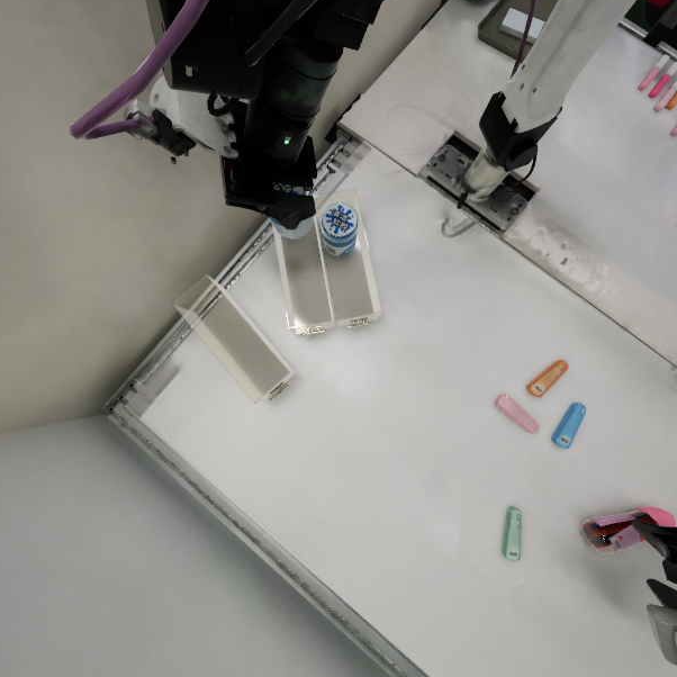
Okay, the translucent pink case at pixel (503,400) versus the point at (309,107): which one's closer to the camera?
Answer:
the point at (309,107)
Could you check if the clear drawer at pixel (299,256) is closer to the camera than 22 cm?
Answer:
no
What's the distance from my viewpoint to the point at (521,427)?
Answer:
49.3 cm
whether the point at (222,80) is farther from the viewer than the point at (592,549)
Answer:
no
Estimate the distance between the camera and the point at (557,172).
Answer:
55.0 cm
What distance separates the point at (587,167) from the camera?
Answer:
55.1 cm
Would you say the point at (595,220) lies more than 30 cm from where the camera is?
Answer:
yes
